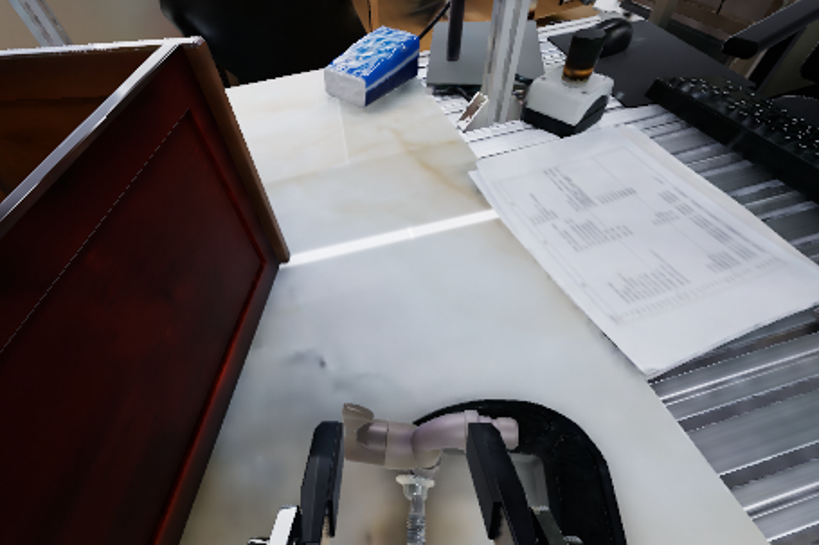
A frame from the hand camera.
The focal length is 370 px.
**Question:** How far ahead along the tool axis is the surface at 405,414 from the TCP? Report lengths in cm. Roughly is fine.
**Answer:** 12

**Question:** Say how far the tool tip is from the surface at 69,250. Report lengths in cm. Roughly is fine.
**Answer:** 17

**Question:** I need to center on the surface at 380,243. Shift left or right?
**Answer:** left

**Question:** Is the surface at 380,243 still farther away than 60 centimetres along the line the tool tip is pointing?
**Answer:** no

**Question:** What's the end-effector-frame vertical offset between the gripper's line and the surface at 380,243? Report lengths in cm. Roughly is fine. Count down as positive.
**Answer:** -4

